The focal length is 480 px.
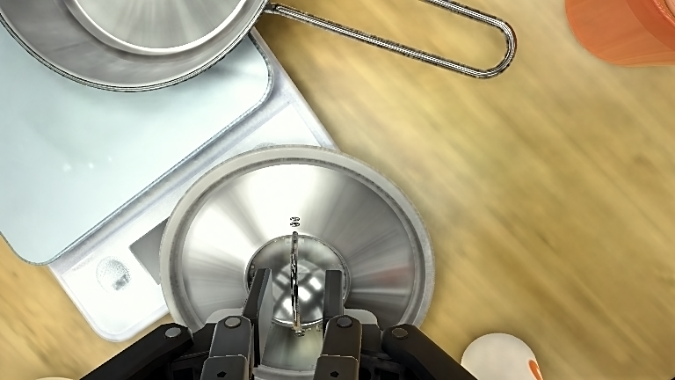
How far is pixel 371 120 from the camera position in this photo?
0.217 metres

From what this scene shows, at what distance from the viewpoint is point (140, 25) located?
0.196m

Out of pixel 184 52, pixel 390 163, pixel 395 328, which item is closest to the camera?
pixel 395 328

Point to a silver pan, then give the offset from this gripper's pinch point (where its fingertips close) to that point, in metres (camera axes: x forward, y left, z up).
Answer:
[179, 31], offset (-0.013, 0.047, 0.107)

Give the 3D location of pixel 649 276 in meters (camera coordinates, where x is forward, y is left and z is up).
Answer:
(0.210, -0.136, -0.038)

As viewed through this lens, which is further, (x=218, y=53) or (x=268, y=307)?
(x=268, y=307)

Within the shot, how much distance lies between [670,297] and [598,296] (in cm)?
2.9

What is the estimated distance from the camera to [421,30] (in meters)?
0.209

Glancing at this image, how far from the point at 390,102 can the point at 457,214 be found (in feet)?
0.192

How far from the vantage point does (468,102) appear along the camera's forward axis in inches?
8.27

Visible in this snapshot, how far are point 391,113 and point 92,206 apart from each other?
0.453 ft

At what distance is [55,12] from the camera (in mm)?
194

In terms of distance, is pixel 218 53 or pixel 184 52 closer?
pixel 218 53

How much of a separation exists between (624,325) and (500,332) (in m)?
0.053

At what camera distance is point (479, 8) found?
20.4cm

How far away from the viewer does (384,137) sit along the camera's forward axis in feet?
0.713

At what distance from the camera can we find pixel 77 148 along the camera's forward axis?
0.685 ft

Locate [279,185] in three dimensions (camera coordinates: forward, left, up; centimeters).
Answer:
(20.2, 2.5, 0.2)
